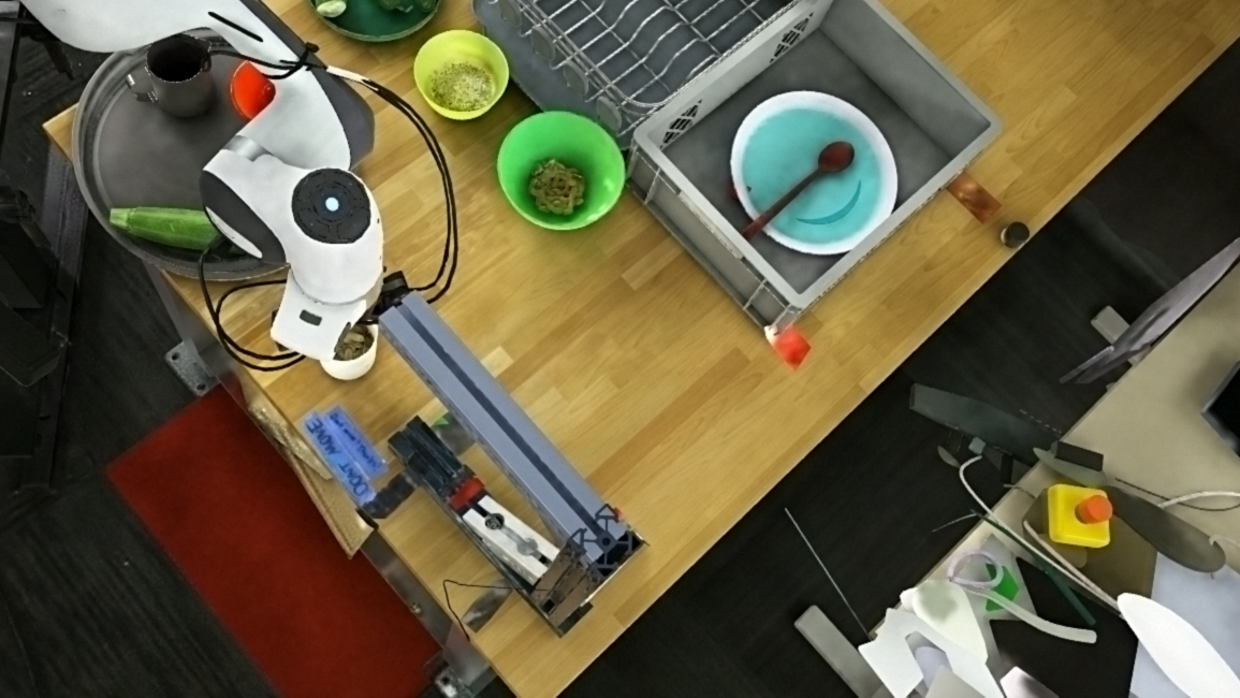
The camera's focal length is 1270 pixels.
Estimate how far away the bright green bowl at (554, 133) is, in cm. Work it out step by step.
True size ~ 15.2 cm
Edges: (534, 114), (589, 224)
Apparent size = sqrt((589 - 534)**2 + (224 - 114)**2) = 123 px
Depth = focal length * true size / apparent size = 1270 * 15.2 / 123 = 156.9 cm
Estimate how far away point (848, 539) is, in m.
2.29
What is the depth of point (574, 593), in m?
1.14
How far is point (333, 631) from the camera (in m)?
2.10
